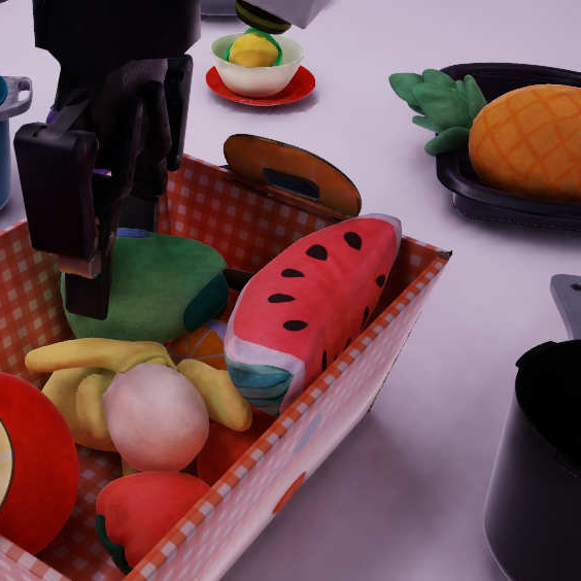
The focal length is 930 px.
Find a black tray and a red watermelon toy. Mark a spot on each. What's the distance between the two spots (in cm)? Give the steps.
Black tray: at (562, 214), depth ≈ 61.3 cm
Red watermelon toy: at (297, 310), depth ≈ 39.6 cm
Gap in the image plane ≈ 21.0 cm
Depth gap = 61.3 - 39.6 = 21.7 cm
Total distance = √(gap in the image plane² + depth gap²) = √(21.0² + 21.7²) = 30.2 cm
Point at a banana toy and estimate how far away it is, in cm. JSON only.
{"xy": [97, 388], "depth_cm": 42.3}
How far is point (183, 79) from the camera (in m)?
0.461
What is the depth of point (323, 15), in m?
0.990
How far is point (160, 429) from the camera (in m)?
0.373
